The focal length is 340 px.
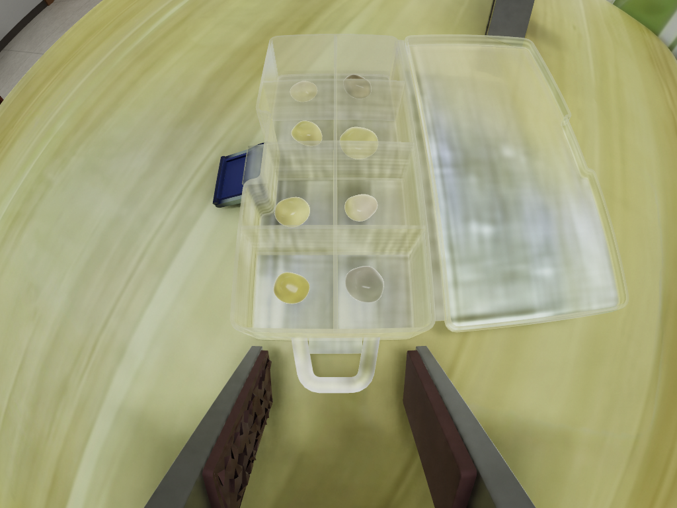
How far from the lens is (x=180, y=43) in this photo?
18.5cm

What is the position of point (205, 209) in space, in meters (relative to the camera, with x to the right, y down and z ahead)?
(-0.058, -0.020, 0.143)

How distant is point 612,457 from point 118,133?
307 millimetres

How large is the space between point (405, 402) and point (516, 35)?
0.185m

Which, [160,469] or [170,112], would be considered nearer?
[160,469]

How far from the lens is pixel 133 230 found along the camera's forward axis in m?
0.139

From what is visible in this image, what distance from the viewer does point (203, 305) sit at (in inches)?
5.07

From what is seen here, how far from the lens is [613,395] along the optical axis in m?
0.115

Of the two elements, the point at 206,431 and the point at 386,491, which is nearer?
the point at 206,431

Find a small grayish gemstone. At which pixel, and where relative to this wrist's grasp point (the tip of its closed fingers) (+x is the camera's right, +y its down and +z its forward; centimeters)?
[369,291], offset (1.1, -2.5, 1.8)

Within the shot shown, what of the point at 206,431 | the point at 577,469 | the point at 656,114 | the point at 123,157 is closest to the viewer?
the point at 206,431

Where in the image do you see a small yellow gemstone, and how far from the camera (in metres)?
(293, 291), 0.122 metres

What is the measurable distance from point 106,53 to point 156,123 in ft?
0.376

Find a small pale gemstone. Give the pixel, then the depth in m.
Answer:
(363,210), 0.133 m

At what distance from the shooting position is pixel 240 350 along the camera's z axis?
12.4 cm

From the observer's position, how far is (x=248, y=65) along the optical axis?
17.4 centimetres

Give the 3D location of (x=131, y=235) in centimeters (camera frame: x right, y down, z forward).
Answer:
(-9.6, -0.9, 13.9)

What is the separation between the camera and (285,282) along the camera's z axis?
0.123 metres

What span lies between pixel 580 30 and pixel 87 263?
1.320ft

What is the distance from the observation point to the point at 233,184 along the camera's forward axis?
0.463ft

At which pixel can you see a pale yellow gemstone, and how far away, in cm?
[287, 211], 13.2 cm
